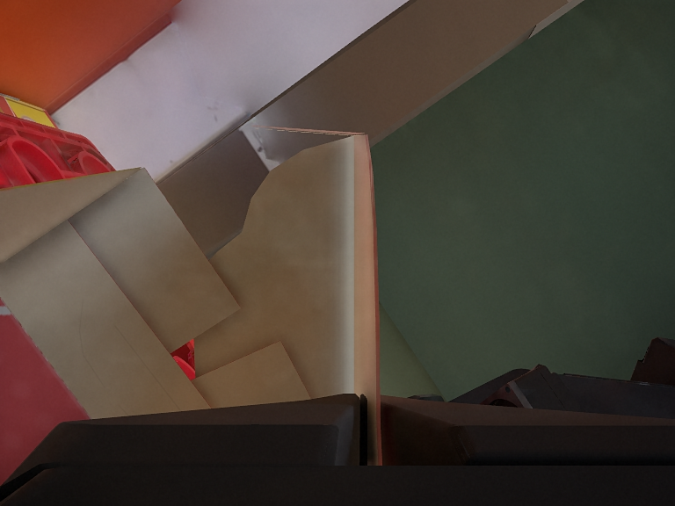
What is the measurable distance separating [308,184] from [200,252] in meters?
0.039

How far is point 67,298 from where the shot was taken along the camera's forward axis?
209 mm

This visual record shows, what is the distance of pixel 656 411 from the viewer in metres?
0.408

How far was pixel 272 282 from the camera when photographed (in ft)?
0.692

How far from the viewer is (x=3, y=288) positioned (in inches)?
8.20

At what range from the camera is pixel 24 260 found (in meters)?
0.207

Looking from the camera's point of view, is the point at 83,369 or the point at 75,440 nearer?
the point at 75,440

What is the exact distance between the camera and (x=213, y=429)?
0.041 meters

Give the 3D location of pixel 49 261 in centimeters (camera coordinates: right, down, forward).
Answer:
(-8.7, 0.3, 20.7)

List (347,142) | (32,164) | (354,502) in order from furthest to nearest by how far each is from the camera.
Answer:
(32,164) → (347,142) → (354,502)

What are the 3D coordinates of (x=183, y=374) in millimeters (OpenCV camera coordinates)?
(-48, 38, 212)

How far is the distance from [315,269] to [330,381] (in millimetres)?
37

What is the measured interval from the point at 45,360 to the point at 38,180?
0.931 feet

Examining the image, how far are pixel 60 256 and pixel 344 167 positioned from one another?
0.090 m

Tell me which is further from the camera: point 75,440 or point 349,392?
point 349,392

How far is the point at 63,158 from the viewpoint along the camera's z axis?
0.377m

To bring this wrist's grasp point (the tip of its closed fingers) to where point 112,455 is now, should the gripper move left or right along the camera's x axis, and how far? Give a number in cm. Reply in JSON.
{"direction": "left", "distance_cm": 1.6}

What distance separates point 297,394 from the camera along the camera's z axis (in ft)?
0.705

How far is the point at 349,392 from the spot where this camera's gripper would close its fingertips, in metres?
0.102

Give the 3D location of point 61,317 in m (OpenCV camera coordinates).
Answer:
(-0.085, 0.020, 0.210)

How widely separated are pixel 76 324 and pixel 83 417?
11.5 centimetres

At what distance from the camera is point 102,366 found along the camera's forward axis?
0.212 metres

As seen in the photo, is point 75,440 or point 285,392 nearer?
point 75,440

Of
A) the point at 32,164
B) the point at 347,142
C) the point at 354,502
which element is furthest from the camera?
the point at 32,164

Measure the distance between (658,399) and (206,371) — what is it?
0.315m

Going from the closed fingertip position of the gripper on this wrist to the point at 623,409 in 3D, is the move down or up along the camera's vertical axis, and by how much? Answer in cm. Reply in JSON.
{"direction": "down", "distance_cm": 6.1}

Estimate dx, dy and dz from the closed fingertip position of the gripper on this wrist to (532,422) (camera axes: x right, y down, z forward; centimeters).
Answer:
(0.9, -1.9, -7.1)
